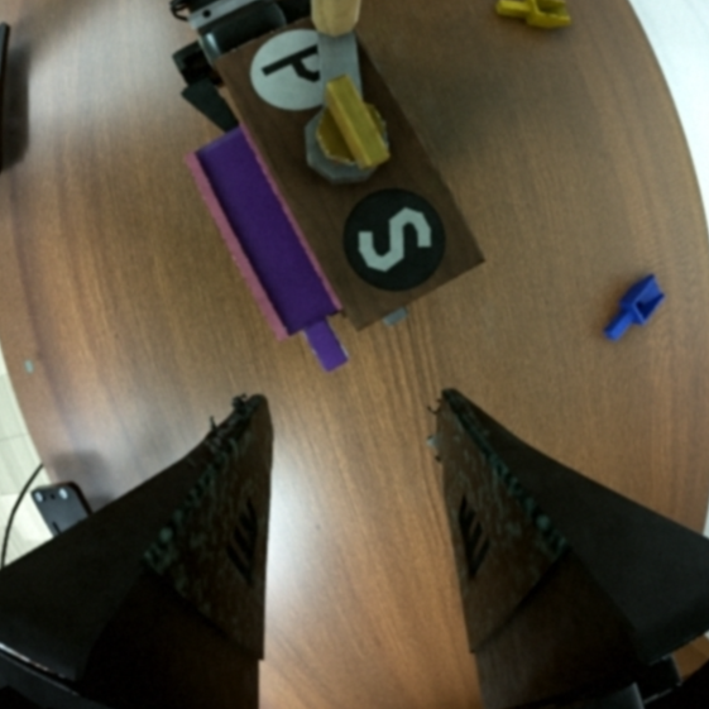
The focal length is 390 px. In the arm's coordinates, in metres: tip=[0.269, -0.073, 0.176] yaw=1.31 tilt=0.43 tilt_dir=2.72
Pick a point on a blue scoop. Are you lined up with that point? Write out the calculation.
Blue scoop: at (642, 305)
Where the gripper would land: (335, 319)
Gap right in the image ≈ 0.313 m
Gap up in the image ≈ -0.002 m
Image right, in the arm's axes = (cos(yaw), sin(yaw)) = (cos(1.31), sin(1.31)) = (0.258, 0.966)
Image up, in the arm's axes = (-sin(yaw), cos(yaw)) = (-0.966, 0.258)
Move = gap right · image right + gap up · image up = 0.313 · (0.258, 0.966) + (-0.002) · (-0.966, 0.258) = (0.083, 0.302) m
Goal = tip + move = (0.269, -0.073) + (0.083, 0.302) = (0.352, 0.229) m
Length of the move = √(0.083² + 0.302²) = 0.313 m
Lined up (within 0.02 m)? 0.313 ≥ 0.02, so no
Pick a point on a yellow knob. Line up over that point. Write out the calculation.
Yellow knob: at (341, 133)
Where the gripper would land: (335, 319)
Gap right in the image ≈ 0.001 m
Gap up in the image ≈ 0.078 m
Image right, in the arm's axes = (cos(yaw), sin(yaw)) = (cos(1.31), sin(1.31)) = (0.258, 0.966)
Image up, in the arm's axes = (-sin(yaw), cos(yaw)) = (-0.966, 0.258)
Move = gap right · image right + gap up · image up = 0.001 · (0.258, 0.966) + 0.078 · (-0.966, 0.258) = (-0.075, 0.021) m
Goal = tip + move = (0.269, -0.073) + (-0.075, 0.021) = (0.194, -0.052) m
Length of the move = √((-0.075)² + 0.021²) = 0.078 m
Lined up to begin with (within 0.02 m)? 0.078 ≥ 0.02, so no
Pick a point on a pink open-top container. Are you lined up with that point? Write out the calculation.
Pink open-top container: at (216, 212)
Where the gripper would land: (335, 319)
Gap right in the image ≈ -0.061 m
Gap up in the image ≈ 0.070 m
Image right, in the arm's axes = (cos(yaw), sin(yaw)) = (cos(1.31), sin(1.31)) = (0.258, 0.966)
Image up, in the arm's axes = (-sin(yaw), cos(yaw)) = (-0.966, 0.258)
Move = gap right · image right + gap up · image up = -0.061 · (0.258, 0.966) + 0.070 · (-0.966, 0.258) = (-0.083, -0.041) m
Goal = tip + move = (0.269, -0.073) + (-0.083, -0.041) = (0.186, -0.114) m
Length of the move = √((-0.083)² + (-0.041)²) = 0.093 m
Lined up (within 0.02 m)? 0.093 ≥ 0.02, so no
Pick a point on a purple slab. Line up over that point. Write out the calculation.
Purple slab: at (252, 200)
Where the gripper would land: (335, 319)
Gap right in the image ≈ -0.043 m
Gap up in the image ≈ 0.075 m
Image right, in the arm's axes = (cos(yaw), sin(yaw)) = (cos(1.31), sin(1.31)) = (0.258, 0.966)
Image up, in the arm's axes = (-sin(yaw), cos(yaw)) = (-0.966, 0.258)
Move = gap right · image right + gap up · image up = -0.043 · (0.258, 0.966) + 0.075 · (-0.966, 0.258) = (-0.084, -0.022) m
Goal = tip + move = (0.269, -0.073) + (-0.084, -0.022) = (0.185, -0.095) m
Length of the move = √((-0.084)² + (-0.022)²) = 0.087 m
Lined up to begin with (within 0.02 m)? 0.087 ≥ 0.02, so no
